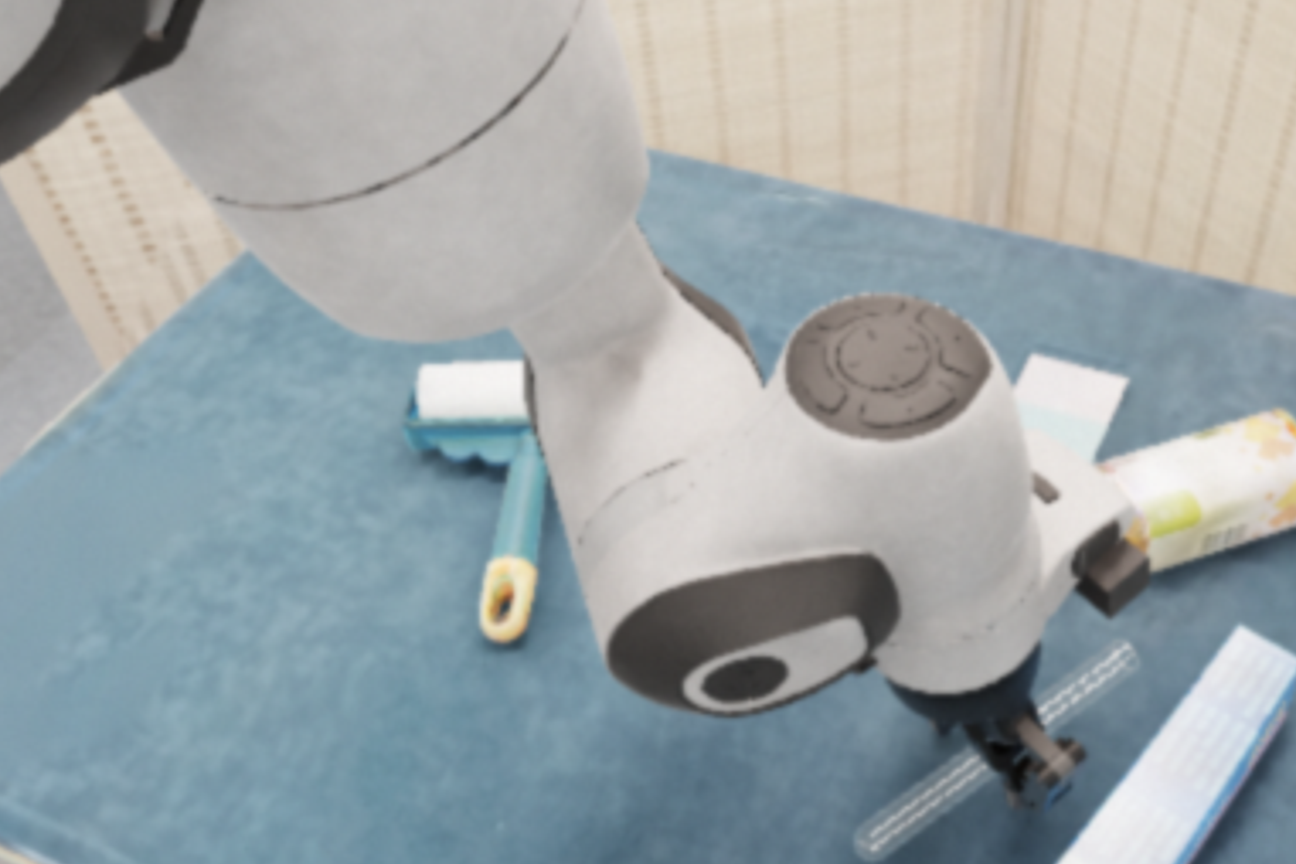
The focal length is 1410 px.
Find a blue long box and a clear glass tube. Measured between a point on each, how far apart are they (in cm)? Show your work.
Blue long box: pixel (1236, 688), depth ~ 73.3 cm
Clear glass tube: pixel (926, 801), depth ~ 73.7 cm
Gap across the image ~ 17.2 cm
Depth gap = 73.7 - 73.3 = 0.4 cm
Straight-line distance = sqrt(gap across the image**2 + depth gap**2) = sqrt(17.2**2 + 0.4**2) = 17.2 cm
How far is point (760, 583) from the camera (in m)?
0.49
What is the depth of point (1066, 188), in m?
1.46
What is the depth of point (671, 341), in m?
0.55
